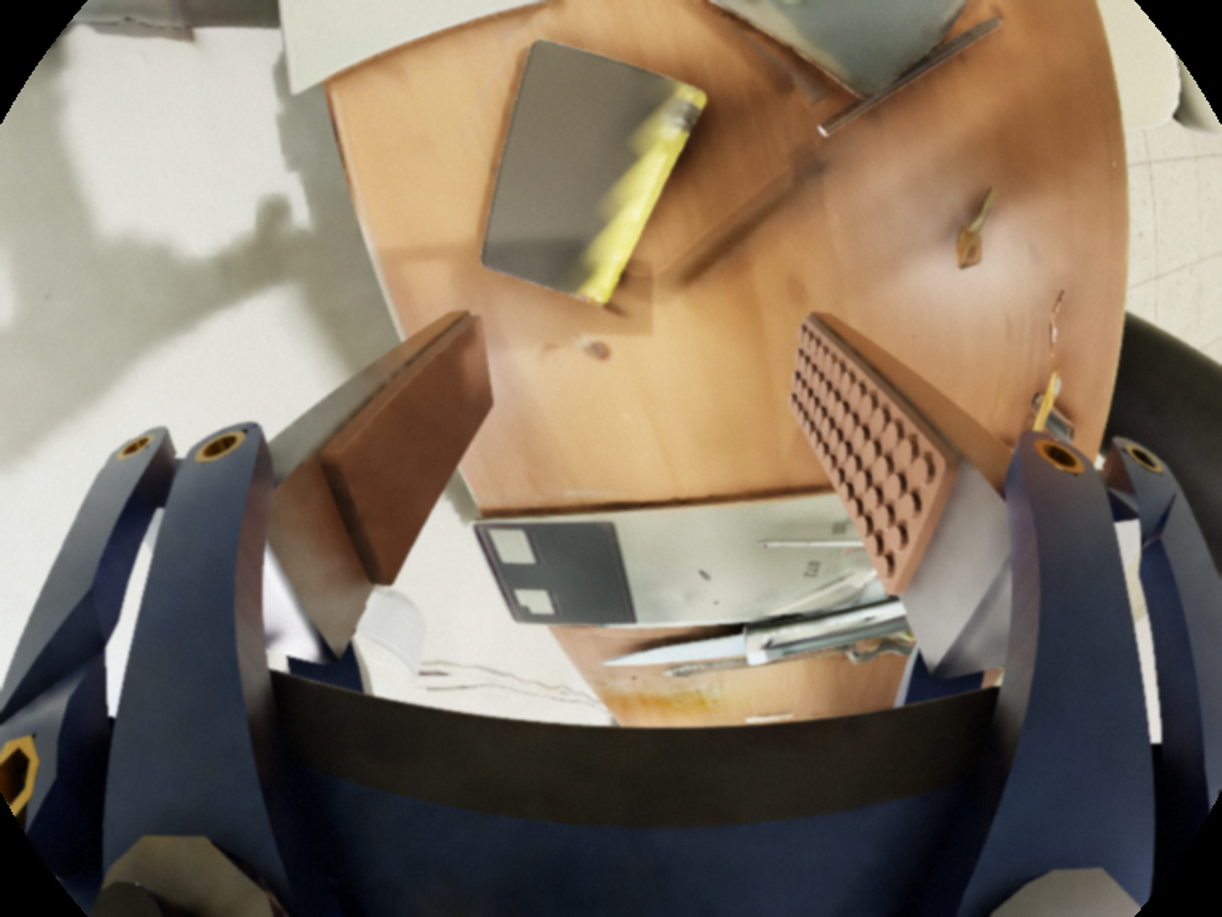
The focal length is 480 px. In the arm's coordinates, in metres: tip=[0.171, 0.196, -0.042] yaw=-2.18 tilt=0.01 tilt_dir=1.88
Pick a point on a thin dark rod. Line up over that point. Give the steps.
Thin dark rod: pixel (828, 129)
Going straight down, the gripper lands at: (640, 303)
Gap right in the picture ≈ 0.050 m
Gap up in the picture ≈ 0.054 m
Picture right, in the arm's axes = (cos(yaw), sin(yaw)) = (cos(-2.18), sin(-2.18)) = (-0.572, -0.820)
Picture up, in the arm's axes = (-sin(yaw), cos(yaw)) = (0.820, -0.572)
Move = gap right × picture right + gap up × picture up = 0.050 × (-0.572, -0.820) + 0.054 × (0.820, -0.572) = (0.016, -0.072) m
Target = tip + move = (0.171, 0.196) + (0.016, -0.072) = (0.187, 0.124) m
Length of the move = √(0.016² + (-0.072)²) = 0.074 m
Already lined up (within 0.02 m)? 0.074 ≥ 0.02, so no
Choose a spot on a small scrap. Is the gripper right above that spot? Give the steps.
Small scrap: pixel (971, 234)
Going straight down, the gripper lands at: (640, 303)
Gap right in the picture ≈ 0.101 m
Gap up in the picture ≈ 0.033 m
Picture right, in the arm's axes = (cos(yaw), sin(yaw)) = (cos(-2.18), sin(-2.18)) = (-0.572, -0.820)
Picture up, in the arm's axes = (-sin(yaw), cos(yaw)) = (0.820, -0.572)
Move = gap right × picture right + gap up × picture up = 0.101 × (-0.572, -0.820) + 0.033 × (0.820, -0.572) = (-0.031, -0.102) m
Target = tip + move = (0.171, 0.196) + (-0.031, -0.102) = (0.140, 0.094) m
Length of the move = √((-0.031)² + (-0.102)²) = 0.107 m
Lined up (within 0.02 m)? 0.107 ≥ 0.02, so no
